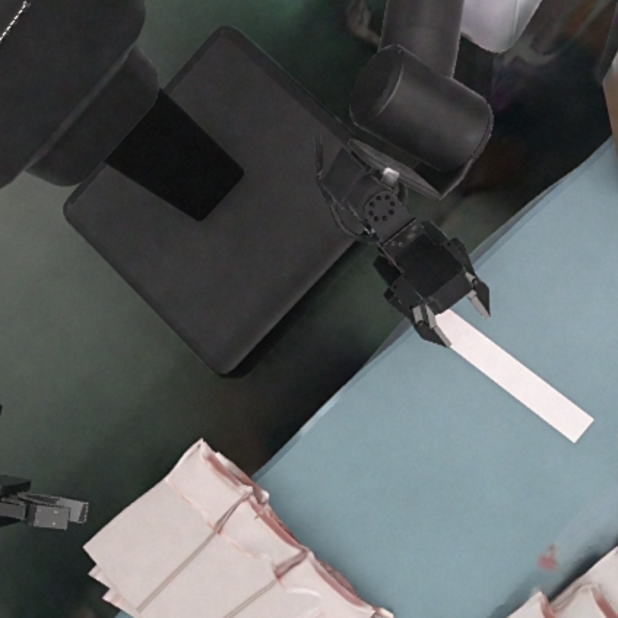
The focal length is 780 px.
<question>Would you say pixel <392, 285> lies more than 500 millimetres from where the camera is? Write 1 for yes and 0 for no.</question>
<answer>1</answer>
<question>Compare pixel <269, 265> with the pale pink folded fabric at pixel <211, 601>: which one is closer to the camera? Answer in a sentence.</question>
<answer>The nearer one is the pale pink folded fabric at pixel <211, 601>.</answer>
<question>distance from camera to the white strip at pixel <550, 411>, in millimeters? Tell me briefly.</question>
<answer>Around 922 millimetres.</answer>
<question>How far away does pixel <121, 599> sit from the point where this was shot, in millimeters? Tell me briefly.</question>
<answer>Roughly 991 millimetres from the viewpoint.</answer>
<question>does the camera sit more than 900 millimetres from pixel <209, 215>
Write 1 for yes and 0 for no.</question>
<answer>1</answer>
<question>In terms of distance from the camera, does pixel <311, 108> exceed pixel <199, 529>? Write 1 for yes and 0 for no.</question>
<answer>1</answer>
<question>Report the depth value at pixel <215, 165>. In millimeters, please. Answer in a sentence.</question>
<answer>The camera is 1548 millimetres from pixel <215, 165>.</answer>
